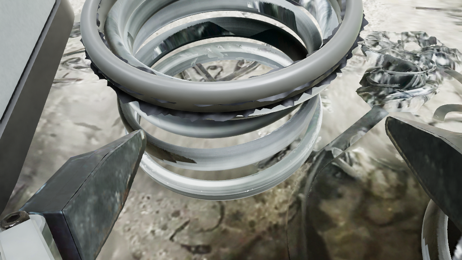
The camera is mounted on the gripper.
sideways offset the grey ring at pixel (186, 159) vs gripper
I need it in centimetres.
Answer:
6.4 centimetres left to line up with the grey ring at pixel (186, 159).
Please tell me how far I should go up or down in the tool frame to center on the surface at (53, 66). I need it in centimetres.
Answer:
For the arm to point straight at the surface at (53, 66), its up/down shift in gripper coordinates is 4.6 centimetres down.
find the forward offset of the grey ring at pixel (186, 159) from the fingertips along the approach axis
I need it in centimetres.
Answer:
Approx. 14.8 centimetres.
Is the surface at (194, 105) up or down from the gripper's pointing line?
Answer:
For pointing at the surface at (194, 105), the required vertical shift in the gripper's frame is down.
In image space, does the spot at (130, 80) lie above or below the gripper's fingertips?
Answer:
The spot at (130, 80) appears above the gripper's fingertips in the photo.
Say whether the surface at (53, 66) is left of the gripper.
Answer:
Yes
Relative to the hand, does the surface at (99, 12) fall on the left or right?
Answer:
Should be left.
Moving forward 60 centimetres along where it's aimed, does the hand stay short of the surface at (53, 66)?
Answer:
No
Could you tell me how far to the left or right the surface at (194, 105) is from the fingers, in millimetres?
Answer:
Looks like 41 millimetres left.
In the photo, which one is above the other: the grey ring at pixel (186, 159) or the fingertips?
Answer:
In the photo, the fingertips are above the grey ring at pixel (186, 159).
